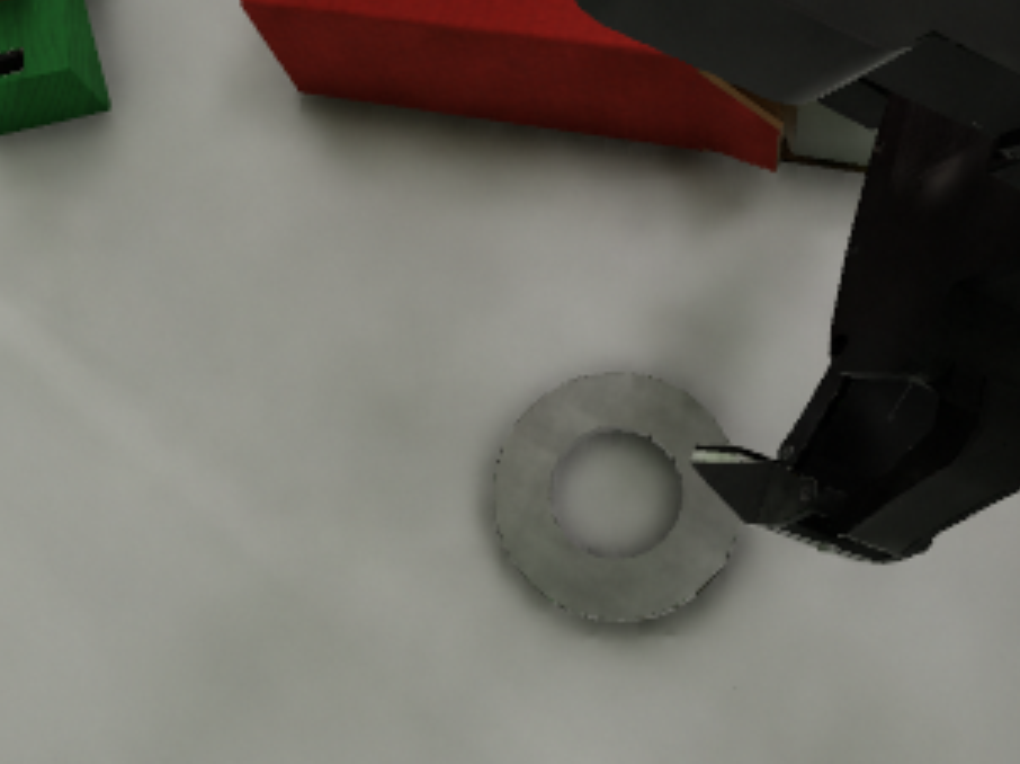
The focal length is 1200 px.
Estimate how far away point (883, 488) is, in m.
0.250
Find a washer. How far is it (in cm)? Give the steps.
Position in the image: (619, 583)
Endpoints: (616, 372), (616, 622)
Apparent span = 622 - 372 = 250 px
Real span ≈ 8.2 cm
Distance = focal length · real span / apparent span = 1200 · 8.2 / 250 = 39.4 cm
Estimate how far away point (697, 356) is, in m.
0.416
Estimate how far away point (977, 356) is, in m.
0.234
